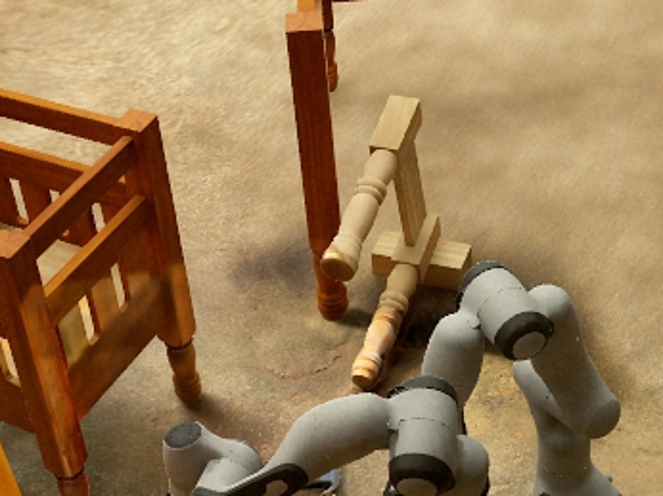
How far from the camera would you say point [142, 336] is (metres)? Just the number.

3.27

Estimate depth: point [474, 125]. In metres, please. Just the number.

4.34

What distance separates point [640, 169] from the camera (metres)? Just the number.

4.11

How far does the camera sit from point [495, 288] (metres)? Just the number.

2.73

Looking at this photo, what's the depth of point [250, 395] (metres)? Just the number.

3.54

